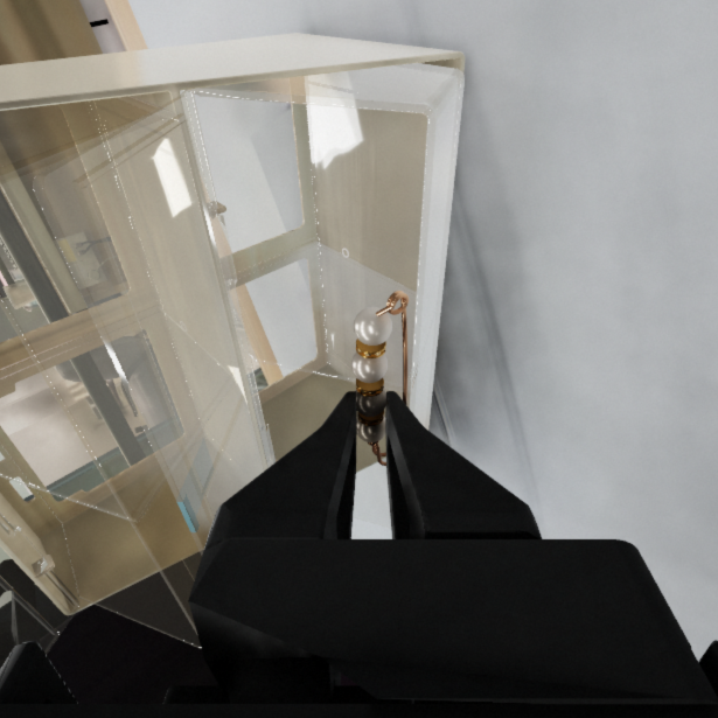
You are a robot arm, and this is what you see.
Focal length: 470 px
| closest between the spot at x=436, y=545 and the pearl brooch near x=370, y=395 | The spot at x=436, y=545. |
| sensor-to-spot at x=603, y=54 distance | 17 cm. |
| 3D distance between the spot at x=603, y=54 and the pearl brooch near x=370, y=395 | 15 cm. |
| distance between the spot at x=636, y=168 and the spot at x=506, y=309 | 10 cm. |
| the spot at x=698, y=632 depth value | 26 cm. |
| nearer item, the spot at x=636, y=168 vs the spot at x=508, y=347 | The spot at x=636, y=168. |
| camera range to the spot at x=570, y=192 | 20 cm. |
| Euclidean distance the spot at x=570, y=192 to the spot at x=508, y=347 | 10 cm. |
